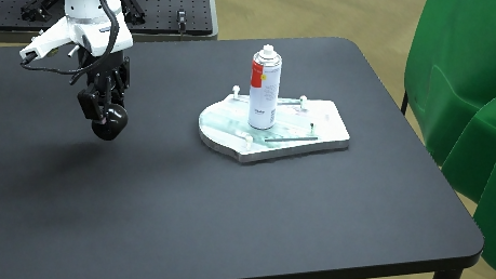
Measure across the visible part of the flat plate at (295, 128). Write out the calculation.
Real size ≈ 28.3 cm
Edge pixels: (200, 117), (348, 141)
Apparent size = sqrt((348 - 200)^2 + (141 - 117)^2) = 150 px
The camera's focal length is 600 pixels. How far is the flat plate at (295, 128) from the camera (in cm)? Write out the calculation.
Depth = focal length * real size / apparent size = 600 * 28.3 / 150 = 113.2 cm
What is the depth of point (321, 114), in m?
1.189
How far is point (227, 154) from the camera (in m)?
1.096
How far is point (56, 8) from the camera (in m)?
1.513
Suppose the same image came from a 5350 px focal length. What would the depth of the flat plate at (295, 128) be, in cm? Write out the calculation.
Depth = focal length * real size / apparent size = 5350 * 28.3 / 150 = 1009.4 cm
